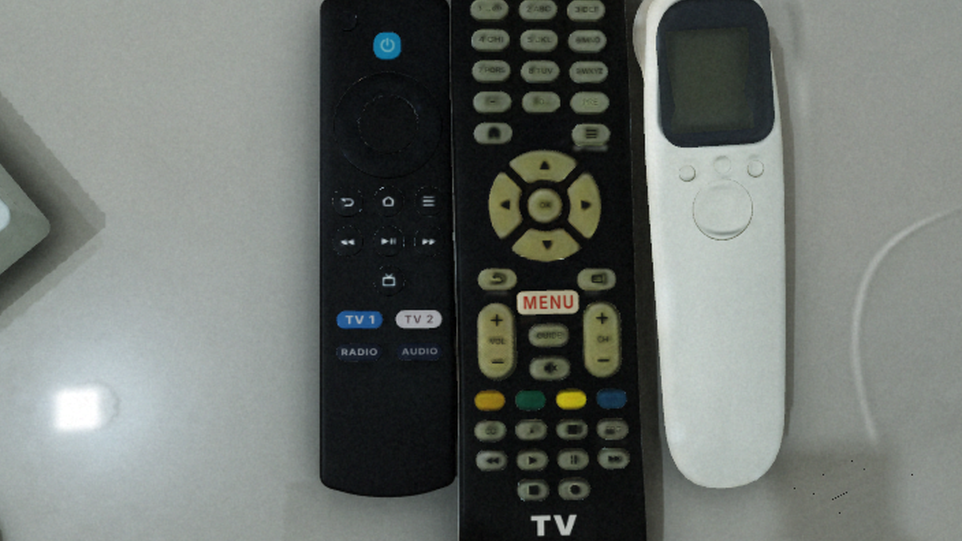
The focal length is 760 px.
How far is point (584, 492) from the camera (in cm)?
20.5
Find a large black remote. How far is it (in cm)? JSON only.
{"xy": [581, 366], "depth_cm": 20.9}
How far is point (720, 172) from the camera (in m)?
0.201
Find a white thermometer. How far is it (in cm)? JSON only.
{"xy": [733, 398], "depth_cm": 20.6}
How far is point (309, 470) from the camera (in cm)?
22.5
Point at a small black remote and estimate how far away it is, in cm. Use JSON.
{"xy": [366, 392], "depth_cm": 20.9}
